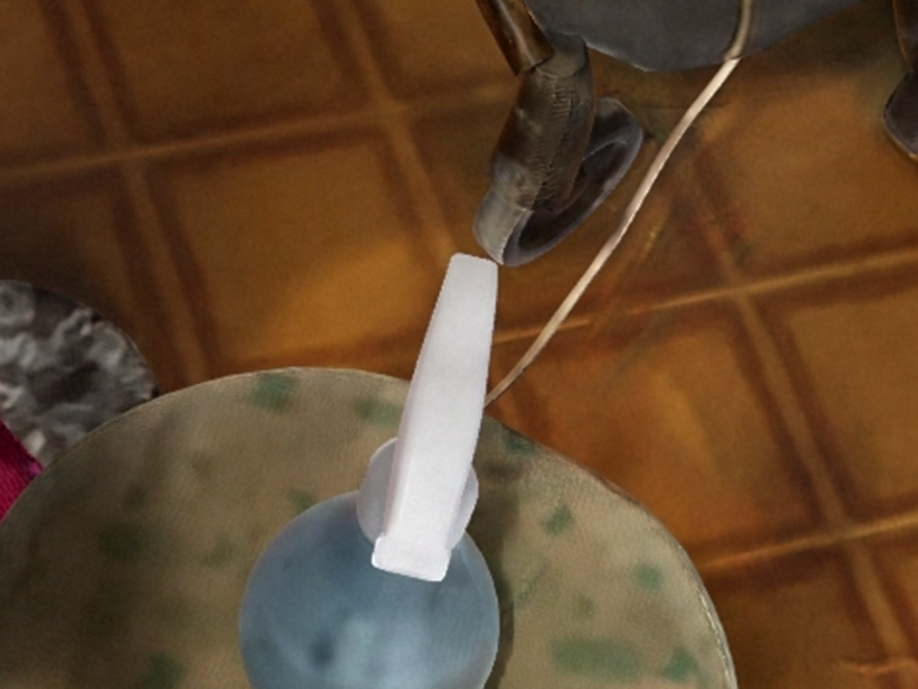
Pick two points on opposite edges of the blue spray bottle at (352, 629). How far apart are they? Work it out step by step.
Real size ≈ 7.9 cm
Edges: (245, 589), (485, 679)
Size in pixels = √((485 - 245)² + (679 - 589)²) = 256 px
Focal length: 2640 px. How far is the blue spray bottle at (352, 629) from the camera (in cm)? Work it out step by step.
Depth = focal length × real size / size in pixels = 2640 × 7.9 / 256 = 81.5 cm
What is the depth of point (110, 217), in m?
1.869
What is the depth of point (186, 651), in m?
0.859
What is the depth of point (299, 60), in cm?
197.2
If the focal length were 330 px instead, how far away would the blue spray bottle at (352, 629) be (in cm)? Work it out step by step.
Depth = focal length × real size / size in pixels = 330 × 7.9 / 256 = 10.2 cm
